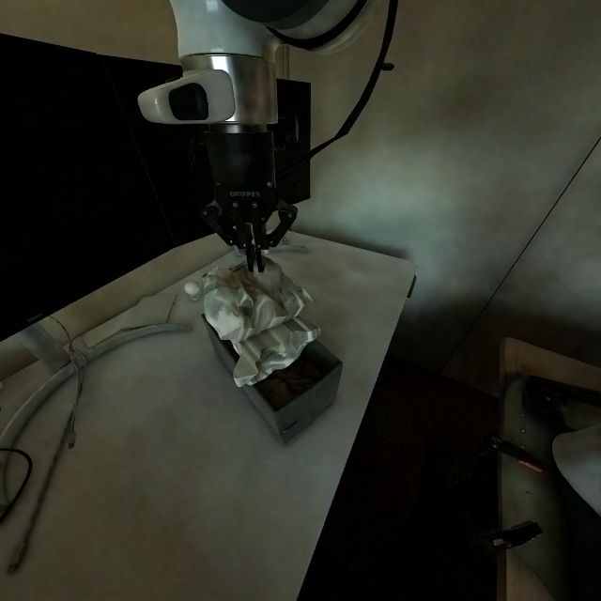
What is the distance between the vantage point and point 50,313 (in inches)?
16.15

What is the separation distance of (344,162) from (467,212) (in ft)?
1.864

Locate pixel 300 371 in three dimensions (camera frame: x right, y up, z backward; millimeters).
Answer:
(-1, -143, -465)

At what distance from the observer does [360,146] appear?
100.2 cm

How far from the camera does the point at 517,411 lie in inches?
20.14

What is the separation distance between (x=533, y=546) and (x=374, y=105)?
4.166ft

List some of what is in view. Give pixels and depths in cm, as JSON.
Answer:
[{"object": "gray box", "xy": [327, 364], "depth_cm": 45.6}, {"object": "cable", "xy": [14, 562], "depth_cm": 31.0}]

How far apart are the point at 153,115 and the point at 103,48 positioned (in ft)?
1.933

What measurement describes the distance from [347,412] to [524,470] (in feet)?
1.098

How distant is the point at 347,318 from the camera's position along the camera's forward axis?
0.694m

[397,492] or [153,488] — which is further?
[397,492]

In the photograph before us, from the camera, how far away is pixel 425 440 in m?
1.162

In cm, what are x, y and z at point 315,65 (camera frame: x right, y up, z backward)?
(5.8, 94.5, -92.8)

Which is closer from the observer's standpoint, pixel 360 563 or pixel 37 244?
pixel 37 244

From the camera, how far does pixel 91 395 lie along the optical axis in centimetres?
49.7

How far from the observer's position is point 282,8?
0.389 ft

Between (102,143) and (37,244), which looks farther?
(102,143)

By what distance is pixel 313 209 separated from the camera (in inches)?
50.23
